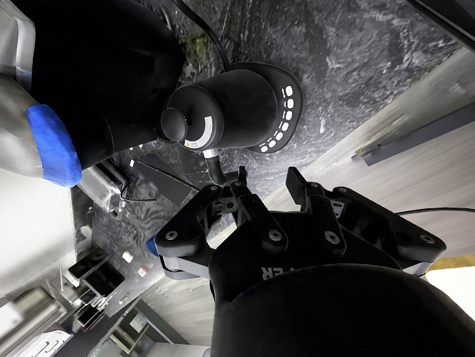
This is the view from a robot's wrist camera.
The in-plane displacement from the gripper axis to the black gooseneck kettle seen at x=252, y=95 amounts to 0.9 cm left and 7.3 cm up.
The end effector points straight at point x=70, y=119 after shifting 25.1 cm left and 4.5 cm up.
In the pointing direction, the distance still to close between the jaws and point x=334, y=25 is 17.7 cm.
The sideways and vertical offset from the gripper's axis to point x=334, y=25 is 11.8 cm right and 16.9 cm up.
